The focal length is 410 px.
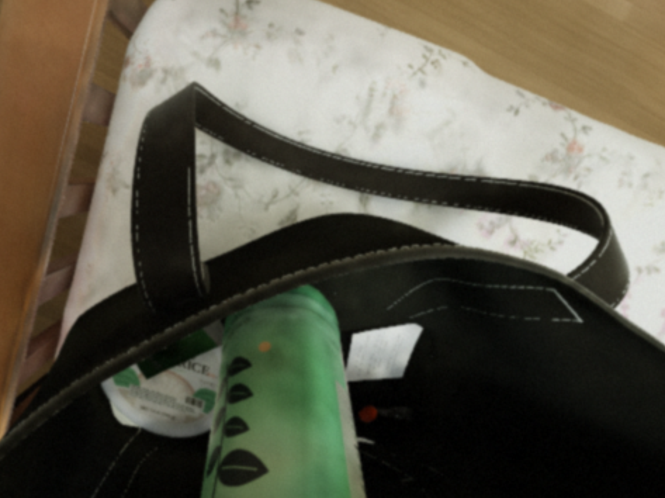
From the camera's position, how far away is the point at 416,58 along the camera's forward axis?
0.42 m

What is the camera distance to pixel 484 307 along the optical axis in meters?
0.31

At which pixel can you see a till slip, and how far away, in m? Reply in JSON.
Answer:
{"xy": [384, 355], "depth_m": 0.448}

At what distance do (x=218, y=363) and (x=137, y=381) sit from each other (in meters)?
0.09

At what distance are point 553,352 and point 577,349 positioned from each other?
0.02 m

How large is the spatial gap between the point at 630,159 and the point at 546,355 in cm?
29.0

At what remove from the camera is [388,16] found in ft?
3.83

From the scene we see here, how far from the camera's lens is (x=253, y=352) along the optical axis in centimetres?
18.0

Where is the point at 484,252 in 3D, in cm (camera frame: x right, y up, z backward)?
(6.2, -0.2, -18.6)

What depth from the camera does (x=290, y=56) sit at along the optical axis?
40.5 cm

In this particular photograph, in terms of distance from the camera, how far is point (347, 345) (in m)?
0.45

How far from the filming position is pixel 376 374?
0.45 meters

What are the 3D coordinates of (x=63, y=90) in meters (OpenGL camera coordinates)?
(-0.201, 0.117, -0.280)

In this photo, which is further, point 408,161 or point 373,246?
point 408,161

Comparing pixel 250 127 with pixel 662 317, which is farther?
pixel 662 317

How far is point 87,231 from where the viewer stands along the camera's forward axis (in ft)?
1.36

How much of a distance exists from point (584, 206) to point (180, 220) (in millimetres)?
270

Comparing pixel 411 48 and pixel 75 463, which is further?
pixel 411 48
